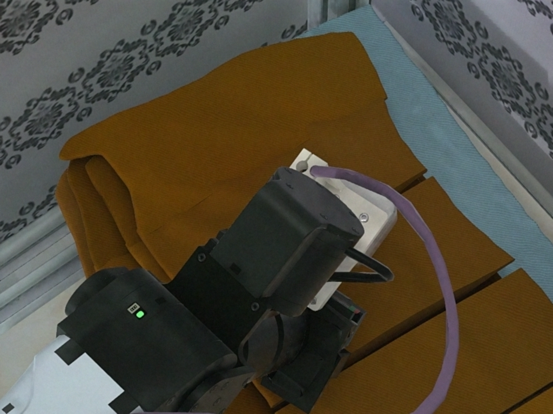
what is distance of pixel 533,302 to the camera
121 centimetres
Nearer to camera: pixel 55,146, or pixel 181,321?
Pixel 181,321
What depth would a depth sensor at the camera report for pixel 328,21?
136 centimetres
